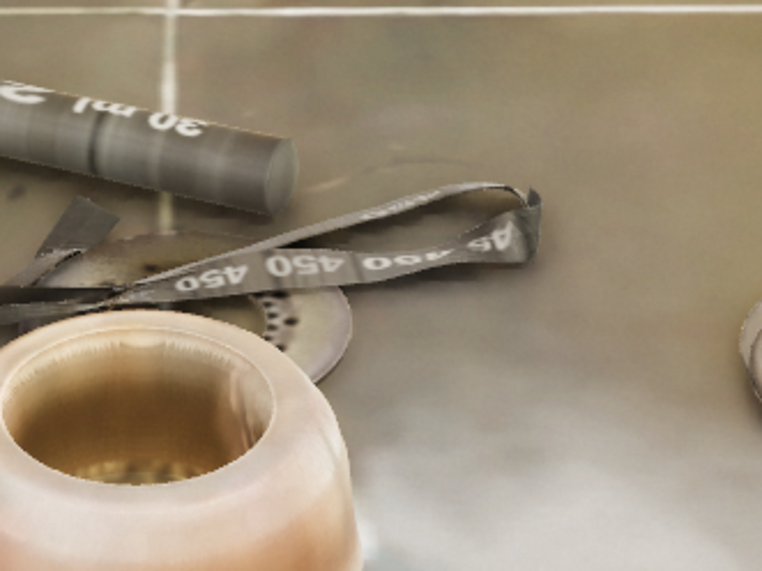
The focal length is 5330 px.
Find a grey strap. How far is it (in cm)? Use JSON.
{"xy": [302, 268], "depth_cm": 163.3}
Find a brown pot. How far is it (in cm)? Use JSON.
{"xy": [150, 445], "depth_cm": 144.2}
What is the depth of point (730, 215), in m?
1.667
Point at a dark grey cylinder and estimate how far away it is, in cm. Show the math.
Pixel: (107, 127)
Edges: (104, 179), (121, 103)
Size in pixels = √((121 − 104)² + (179 − 103)²) = 78 px
True size ≈ 2.4 cm
Depth = focal length × true size / size in pixels = 5330 × 2.4 / 78 = 164.0 cm
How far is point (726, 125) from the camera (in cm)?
171.1
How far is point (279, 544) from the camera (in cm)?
136.8
